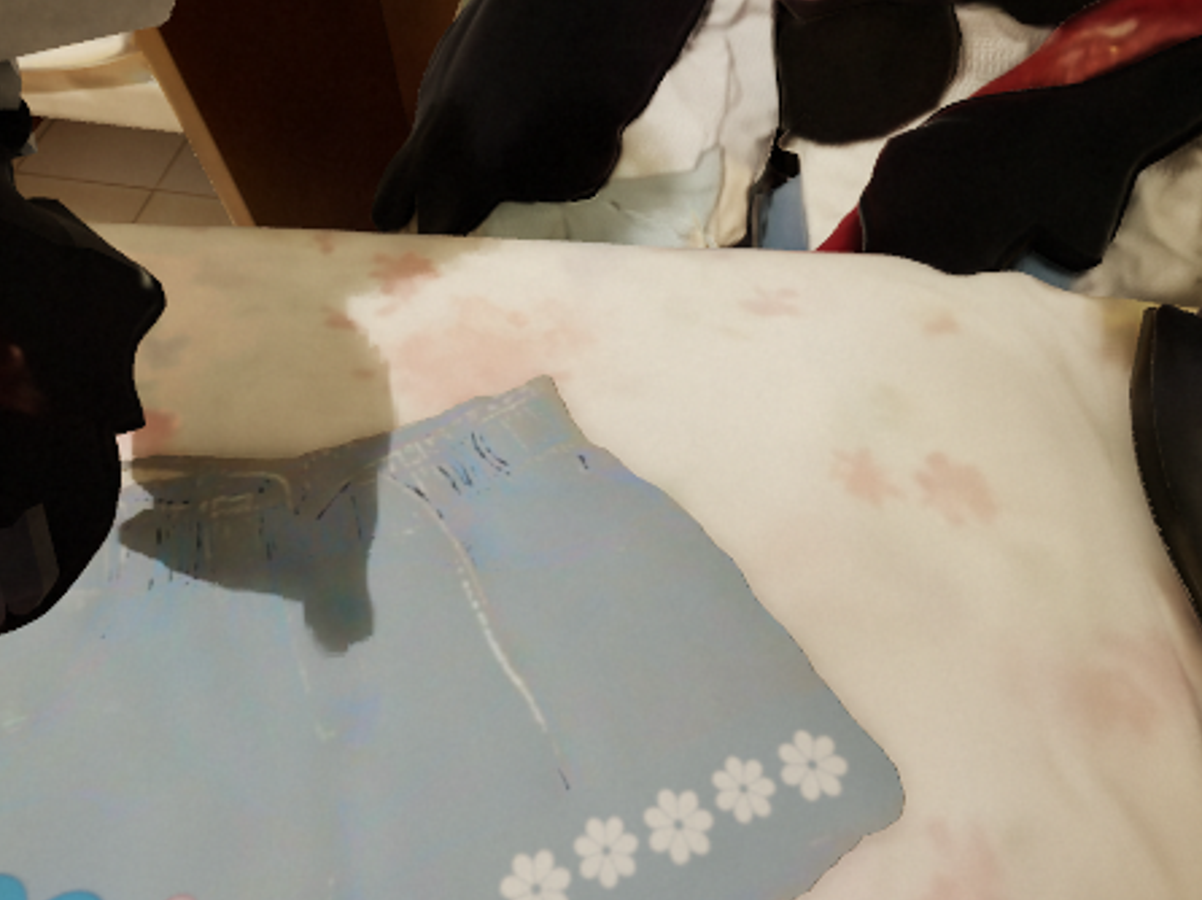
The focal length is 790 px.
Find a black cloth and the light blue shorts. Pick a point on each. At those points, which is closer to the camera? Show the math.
Black cloth: at (885, 52), depth ≈ 57.2 cm
Light blue shorts: at (346, 758), depth ≈ 31.3 cm
Compare the depths: 31.3 < 57.2
Closer to the camera: light blue shorts
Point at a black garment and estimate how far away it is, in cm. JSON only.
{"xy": [497, 119], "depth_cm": 59.4}
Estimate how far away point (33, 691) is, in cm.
32.4
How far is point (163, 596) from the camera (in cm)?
34.7
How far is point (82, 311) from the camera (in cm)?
27.3
